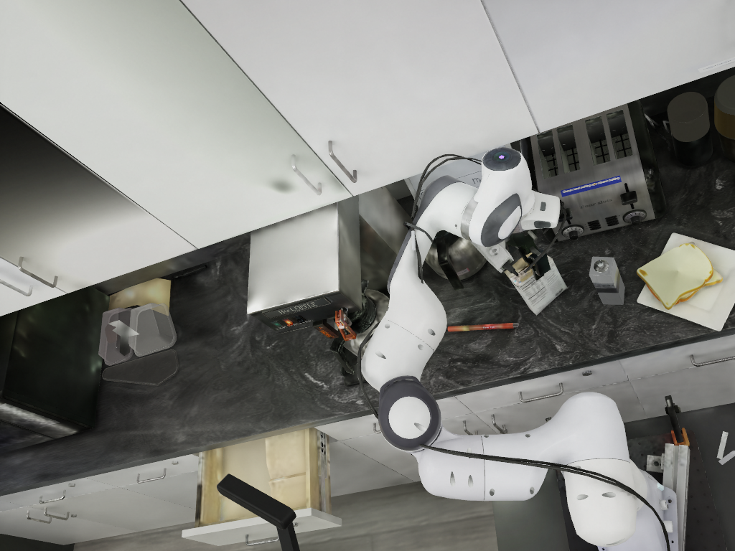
How far off is the bread slice at (670, 274) from whoever took this picture in feet? Number only. Answer: 5.2
Tell me whether the clear plastic container at (140, 324) is closer to the camera than the translucent grey container at (609, 285). Reply YES or NO. Answer: NO
Estimate the camera's range to the black canister at (687, 126). I need it in feet. Number only. Answer: 5.3
What's the distance from my viewpoint to the spot at pixel (95, 74) in feet? Number only. Answer: 4.0
